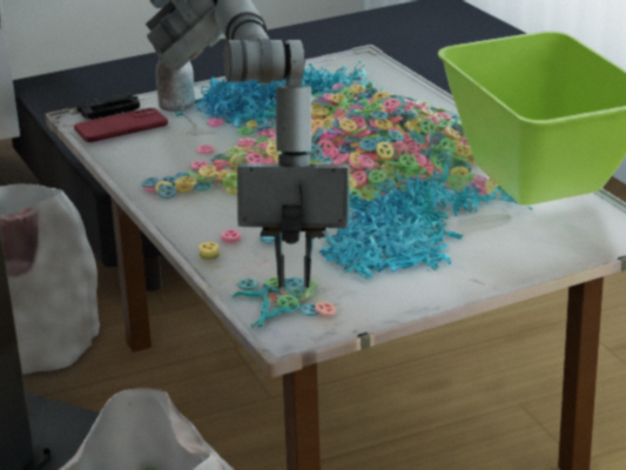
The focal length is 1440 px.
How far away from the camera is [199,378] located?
2761mm

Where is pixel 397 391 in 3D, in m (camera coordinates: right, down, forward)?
(0.158, 0.293, 2.701)

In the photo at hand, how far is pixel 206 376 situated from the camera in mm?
2767

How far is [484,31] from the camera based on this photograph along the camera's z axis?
3639mm

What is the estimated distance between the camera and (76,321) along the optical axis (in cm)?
279.6

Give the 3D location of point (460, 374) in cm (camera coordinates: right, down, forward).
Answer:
(28.2, 26.5, 274.7)

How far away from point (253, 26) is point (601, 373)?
1106 millimetres

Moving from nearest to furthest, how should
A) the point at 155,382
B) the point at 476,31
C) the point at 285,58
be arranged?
the point at 285,58
the point at 155,382
the point at 476,31

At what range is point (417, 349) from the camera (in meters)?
2.83

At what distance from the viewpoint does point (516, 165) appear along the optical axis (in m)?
2.21

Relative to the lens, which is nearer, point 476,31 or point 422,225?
point 422,225

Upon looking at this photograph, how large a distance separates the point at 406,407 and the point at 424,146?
20.04 inches

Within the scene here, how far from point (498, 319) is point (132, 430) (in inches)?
39.20

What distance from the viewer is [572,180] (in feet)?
7.36

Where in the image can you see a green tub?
(543, 92)

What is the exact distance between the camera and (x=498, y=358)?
279.0 centimetres

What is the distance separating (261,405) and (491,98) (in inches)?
31.56

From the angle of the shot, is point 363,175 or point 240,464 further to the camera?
point 240,464
